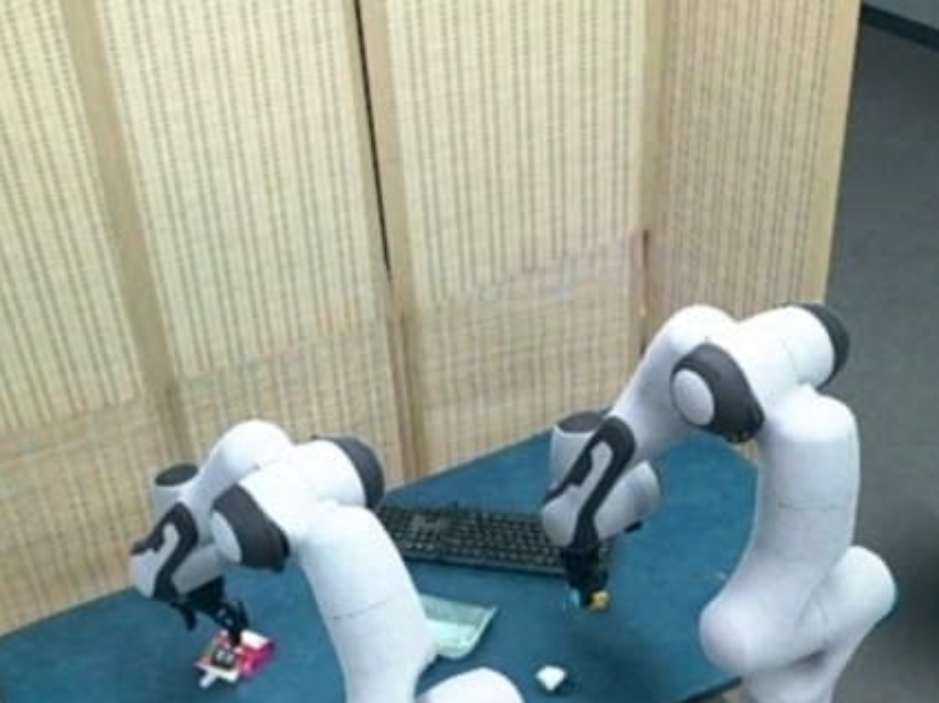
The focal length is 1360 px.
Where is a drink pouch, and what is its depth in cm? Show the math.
Position in the image: (226, 657)
Edge pixels: (214, 675), (254, 634)
Size in pixels = √((254 − 214)² + (675 − 634)²) = 57 px
True size ≈ 10.0 cm
Depth = focal length × true size ÷ size in pixels = 1360 × 10.0 ÷ 57 = 238.6 cm
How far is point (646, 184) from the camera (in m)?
2.609
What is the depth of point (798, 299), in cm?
226.9
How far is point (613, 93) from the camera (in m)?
2.485
